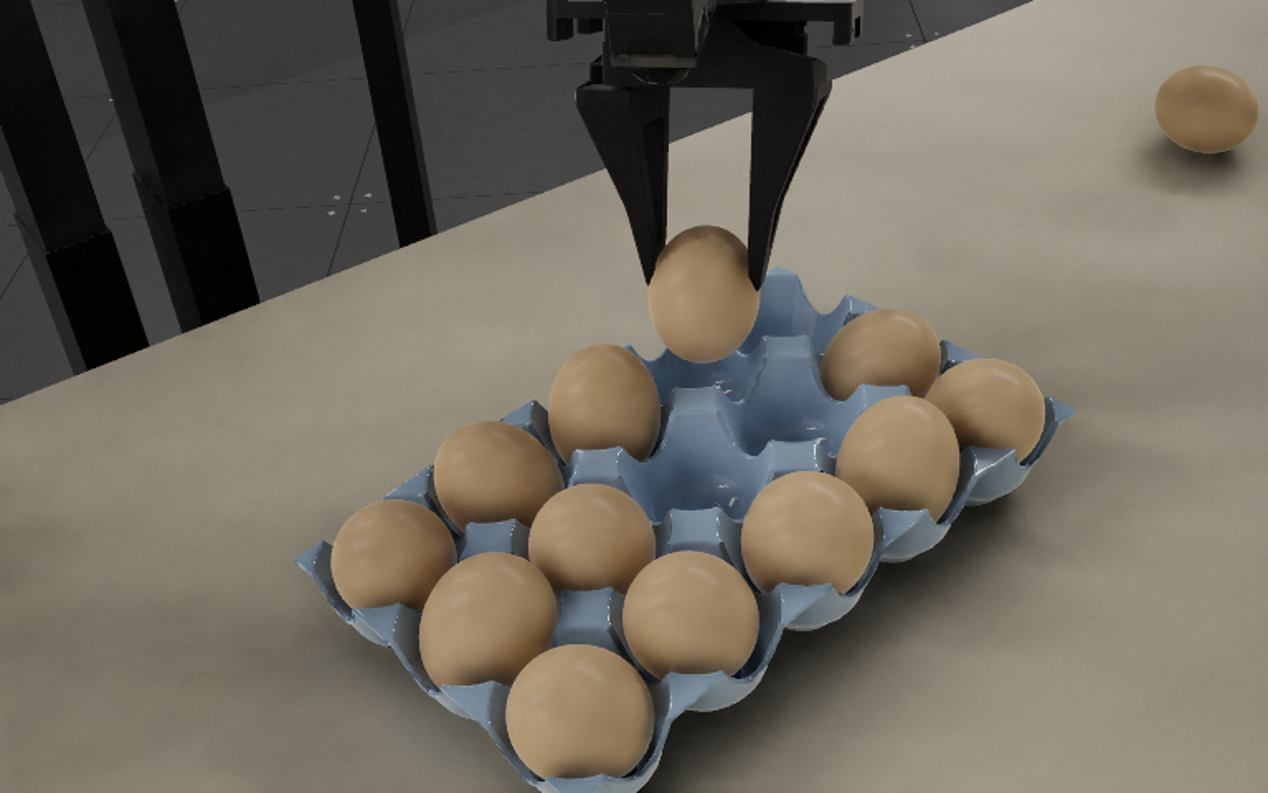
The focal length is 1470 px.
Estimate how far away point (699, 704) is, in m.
0.440
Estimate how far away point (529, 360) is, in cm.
61.9
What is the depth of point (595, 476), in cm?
49.3
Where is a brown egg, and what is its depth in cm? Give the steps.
Location: (590, 698)
Edge pixels: (505, 713), (653, 709)
Span in the image = sqrt((653 - 505)**2 + (713 - 709)**2) = 148 px
True span ~ 4.3 cm
Distance = focal length * true span / span in the image = 1470 * 4.3 / 148 = 42.7 cm
